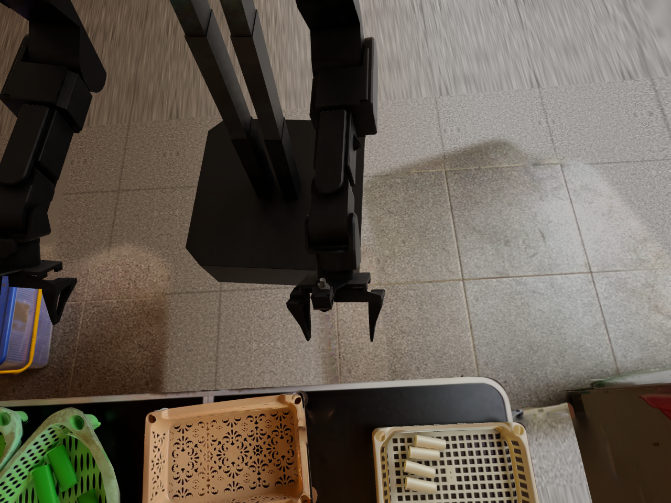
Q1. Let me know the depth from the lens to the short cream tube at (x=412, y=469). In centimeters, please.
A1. About 74 cm.

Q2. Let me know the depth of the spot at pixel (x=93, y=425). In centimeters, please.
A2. About 78 cm.

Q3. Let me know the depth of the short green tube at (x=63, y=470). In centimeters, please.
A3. About 76 cm.

